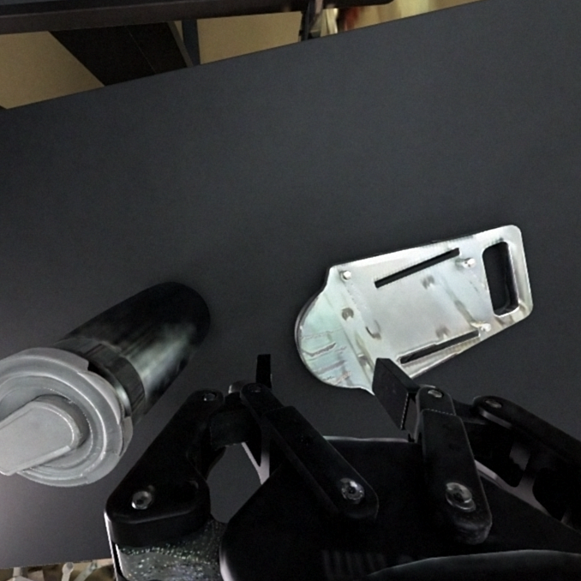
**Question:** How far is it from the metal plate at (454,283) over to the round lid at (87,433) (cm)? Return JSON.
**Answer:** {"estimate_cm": 39.0}

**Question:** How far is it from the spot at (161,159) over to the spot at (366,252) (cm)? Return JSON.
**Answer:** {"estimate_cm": 26.3}

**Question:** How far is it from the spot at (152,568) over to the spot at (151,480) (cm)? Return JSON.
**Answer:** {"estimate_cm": 1.9}

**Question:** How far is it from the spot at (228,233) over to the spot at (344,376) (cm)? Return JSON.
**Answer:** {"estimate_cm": 23.6}

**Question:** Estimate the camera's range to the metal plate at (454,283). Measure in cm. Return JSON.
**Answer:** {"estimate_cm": 37.1}

